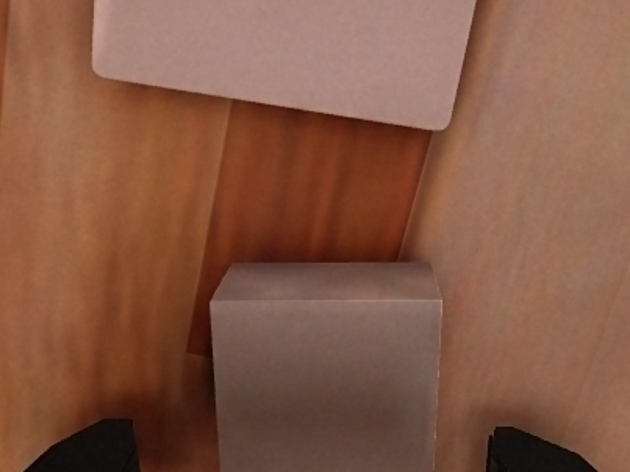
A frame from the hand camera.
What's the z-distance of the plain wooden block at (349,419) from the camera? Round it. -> 0.08 m
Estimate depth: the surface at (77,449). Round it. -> 0.08 m
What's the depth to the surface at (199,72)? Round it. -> 0.08 m
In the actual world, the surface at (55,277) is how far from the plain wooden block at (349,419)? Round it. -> 0.05 m
